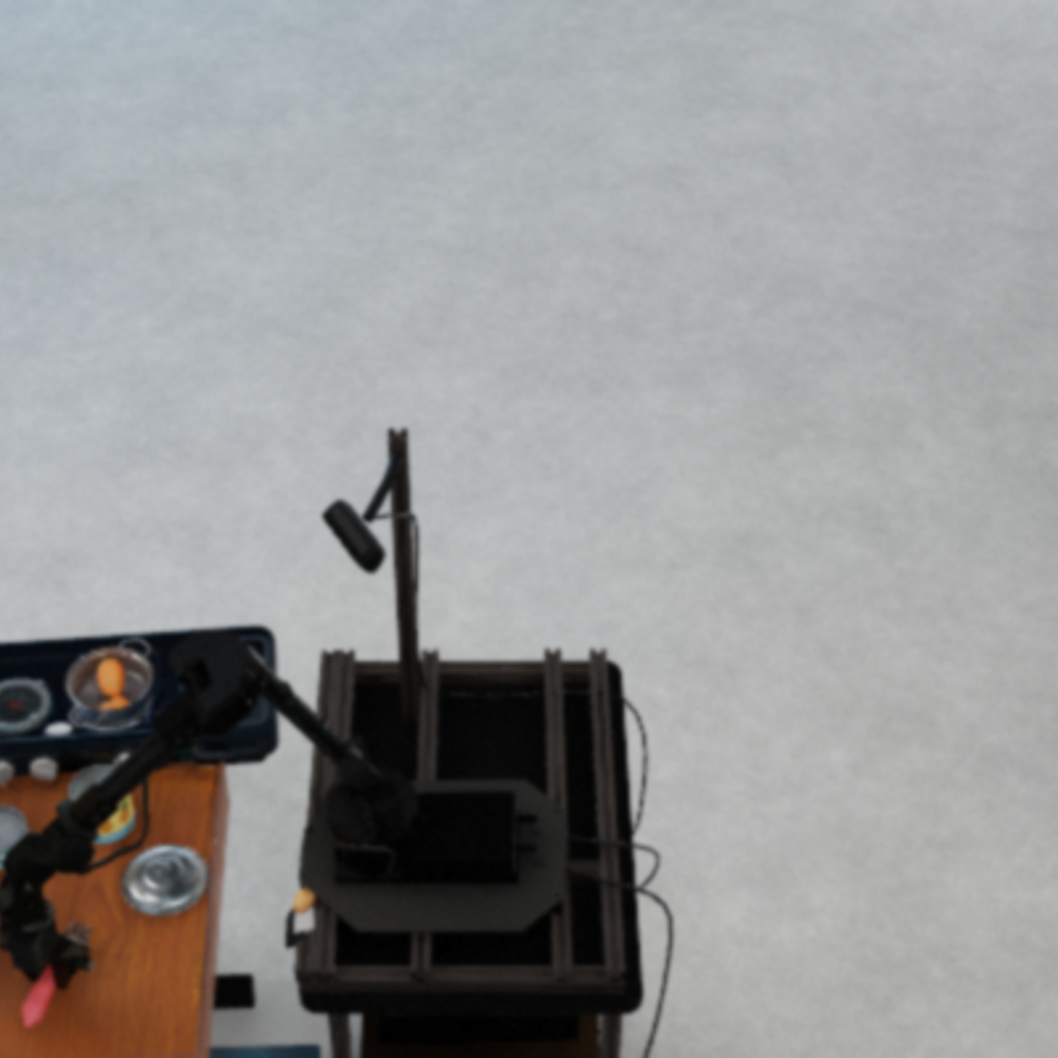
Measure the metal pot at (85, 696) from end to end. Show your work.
Real span ≈ 9.9 cm
Edge pixels: (66, 691), (153, 675)
Span in pixels = √((153 − 66)² + (691 − 675)²) = 88 px
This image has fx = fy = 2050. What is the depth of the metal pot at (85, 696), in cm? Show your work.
Depth = focal length × real span ÷ span in pixels = 2050 × 9.9 ÷ 88 = 230.6 cm
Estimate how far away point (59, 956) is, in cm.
202.5
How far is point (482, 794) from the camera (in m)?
2.179
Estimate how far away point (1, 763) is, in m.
2.295
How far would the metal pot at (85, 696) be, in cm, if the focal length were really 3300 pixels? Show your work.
Depth = focal length × real span ÷ span in pixels = 3300 × 9.9 ÷ 88 = 371.2 cm
